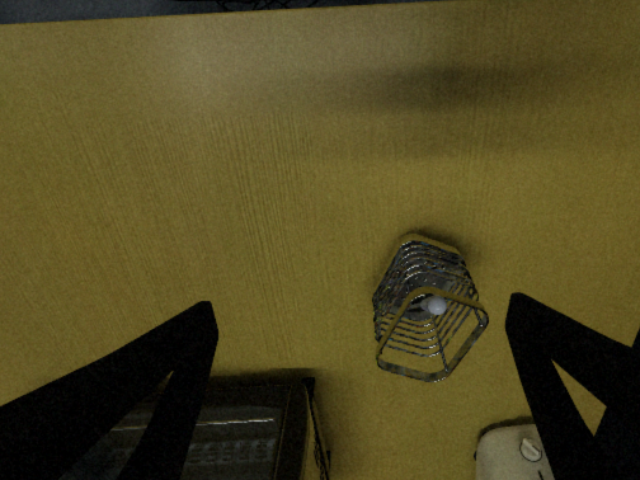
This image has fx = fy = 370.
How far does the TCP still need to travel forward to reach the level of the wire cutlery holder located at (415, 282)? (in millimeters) 244 mm more.
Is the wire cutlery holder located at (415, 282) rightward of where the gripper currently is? yes
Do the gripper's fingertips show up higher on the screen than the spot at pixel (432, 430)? Yes.
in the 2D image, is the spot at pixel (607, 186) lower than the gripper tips No.
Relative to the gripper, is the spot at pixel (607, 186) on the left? no
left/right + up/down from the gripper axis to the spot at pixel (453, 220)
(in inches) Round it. Aligning the claw with the spot at pixel (453, 220) in the gripper frame takes 4 in to the right and 4 in down.
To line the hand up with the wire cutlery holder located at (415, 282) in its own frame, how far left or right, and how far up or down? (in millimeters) In the gripper's own frame, pointing the fingers straight at the wire cutlery holder located at (415, 282) calls for a shift of 64 mm to the right and 179 mm down.
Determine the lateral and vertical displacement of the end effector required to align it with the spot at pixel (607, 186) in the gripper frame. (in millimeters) The sideways and vertical offset from the gripper's axis to the spot at pixel (607, 186) is 254 mm to the right and 67 mm down.
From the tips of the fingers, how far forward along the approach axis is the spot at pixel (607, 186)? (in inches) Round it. Estimated 10 in.
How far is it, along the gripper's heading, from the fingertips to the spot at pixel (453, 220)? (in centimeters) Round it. Something like 25 cm.
